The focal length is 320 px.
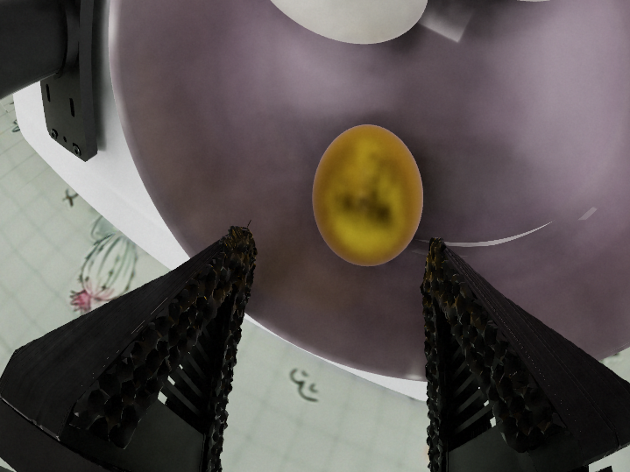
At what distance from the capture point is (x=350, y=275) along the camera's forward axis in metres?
0.15

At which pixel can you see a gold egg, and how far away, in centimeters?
[379,215], 10.4 centimeters

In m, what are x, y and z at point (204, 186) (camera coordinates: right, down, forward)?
(-0.043, -0.018, 0.118)

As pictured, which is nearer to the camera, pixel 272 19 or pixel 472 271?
pixel 472 271

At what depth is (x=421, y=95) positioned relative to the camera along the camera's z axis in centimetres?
11.1

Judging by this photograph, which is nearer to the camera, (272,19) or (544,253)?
(272,19)

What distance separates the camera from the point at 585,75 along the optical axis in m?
0.08

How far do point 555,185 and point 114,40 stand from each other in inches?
6.85

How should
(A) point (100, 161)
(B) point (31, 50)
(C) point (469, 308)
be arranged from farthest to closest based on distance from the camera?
1. (A) point (100, 161)
2. (B) point (31, 50)
3. (C) point (469, 308)

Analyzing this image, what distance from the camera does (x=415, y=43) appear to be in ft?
0.32

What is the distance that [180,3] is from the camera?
74 mm

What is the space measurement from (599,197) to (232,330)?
0.517 ft

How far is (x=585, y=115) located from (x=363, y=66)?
0.10 m

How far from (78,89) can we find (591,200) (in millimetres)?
299

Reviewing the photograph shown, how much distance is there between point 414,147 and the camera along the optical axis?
126mm

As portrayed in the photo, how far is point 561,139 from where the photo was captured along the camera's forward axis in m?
0.10

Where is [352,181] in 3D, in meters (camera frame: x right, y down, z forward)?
(0.012, -0.018, 0.101)

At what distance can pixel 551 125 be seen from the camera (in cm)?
9.7
